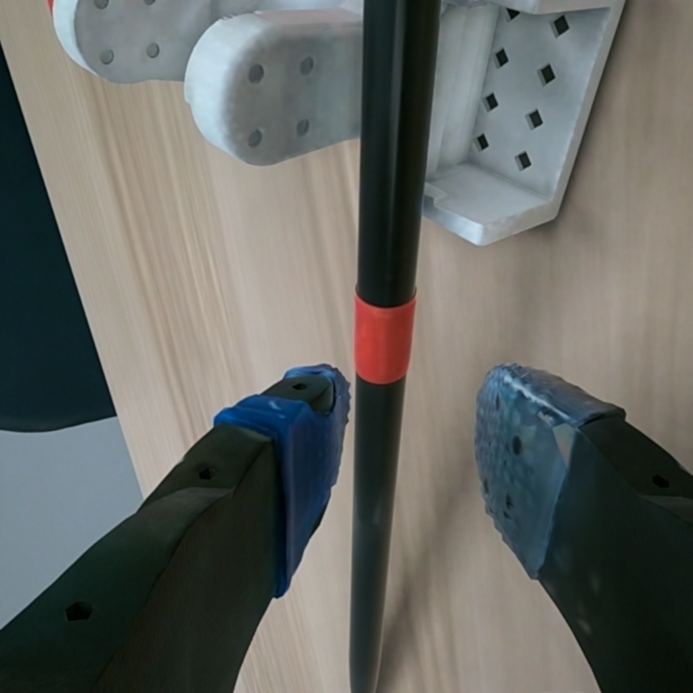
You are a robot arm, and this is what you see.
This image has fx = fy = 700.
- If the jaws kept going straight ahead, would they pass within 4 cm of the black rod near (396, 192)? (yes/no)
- Yes
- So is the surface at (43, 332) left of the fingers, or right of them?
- left
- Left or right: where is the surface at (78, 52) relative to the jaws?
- Left, no doubt.
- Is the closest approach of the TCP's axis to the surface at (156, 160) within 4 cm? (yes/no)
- No
